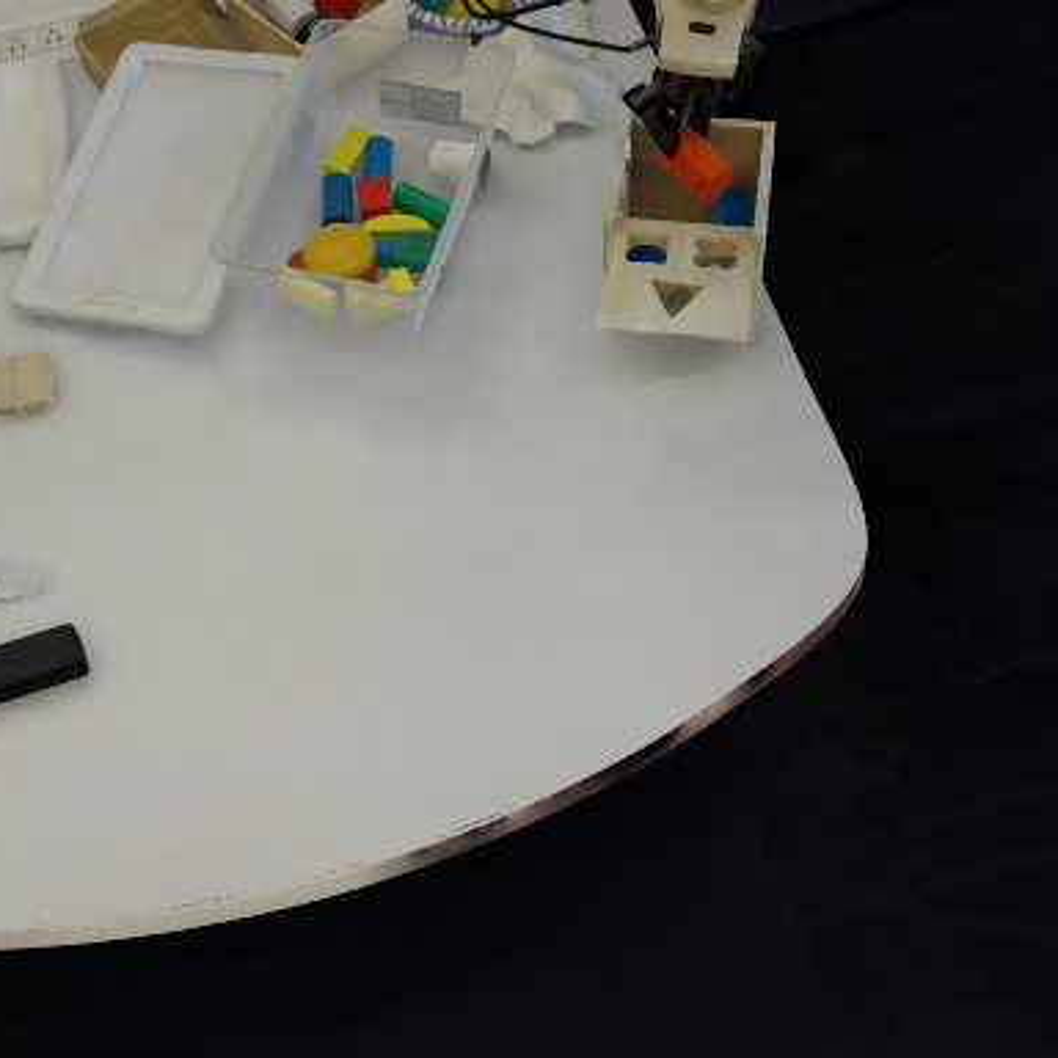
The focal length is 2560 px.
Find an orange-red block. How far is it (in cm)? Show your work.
Position in the image: (701, 174)
Endpoints: (678, 146), (724, 192)
Span in pixels = sqrt((724 - 678)^2 + (192 - 146)^2) = 65 px
Real span ≈ 5.8 cm
Depth = focal length * real span / span in pixels = 2560 * 5.8 / 65 = 228.4 cm
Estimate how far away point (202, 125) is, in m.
2.482
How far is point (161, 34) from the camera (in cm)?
256.5
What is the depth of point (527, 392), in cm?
231.9
